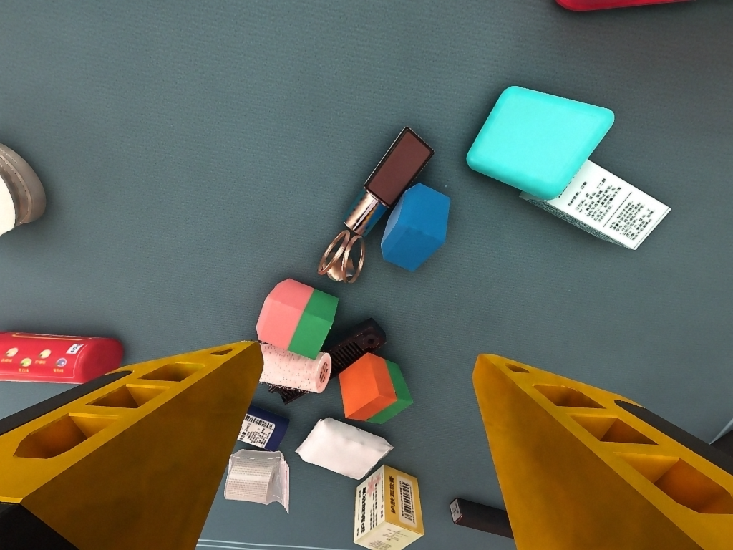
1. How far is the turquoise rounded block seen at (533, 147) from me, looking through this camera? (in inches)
Estimated at 4.6 in.
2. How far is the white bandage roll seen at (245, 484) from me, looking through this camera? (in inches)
Estimated at 8.6 in.
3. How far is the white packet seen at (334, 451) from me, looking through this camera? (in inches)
Estimated at 8.6 in.
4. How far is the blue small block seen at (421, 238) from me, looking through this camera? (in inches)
Estimated at 4.7 in.
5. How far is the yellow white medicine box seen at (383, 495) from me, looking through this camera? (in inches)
Estimated at 9.1 in.
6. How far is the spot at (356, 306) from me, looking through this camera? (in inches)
Estimated at 7.3 in.
